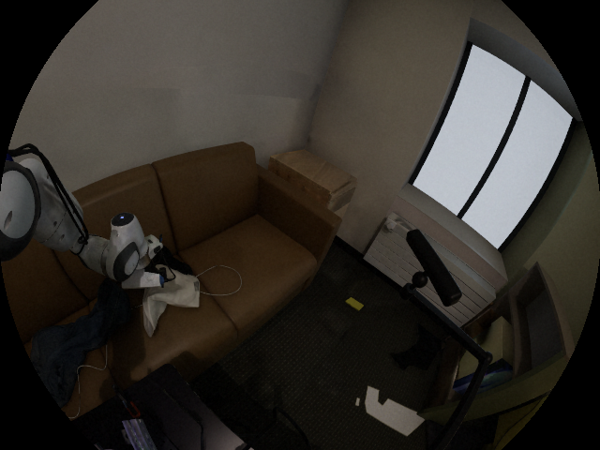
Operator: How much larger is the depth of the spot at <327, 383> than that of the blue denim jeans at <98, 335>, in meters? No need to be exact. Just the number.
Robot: 0.57
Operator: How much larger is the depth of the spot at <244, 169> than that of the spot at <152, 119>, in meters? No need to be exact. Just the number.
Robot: 0.43
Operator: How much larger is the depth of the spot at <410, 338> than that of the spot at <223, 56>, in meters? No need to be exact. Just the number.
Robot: 0.60
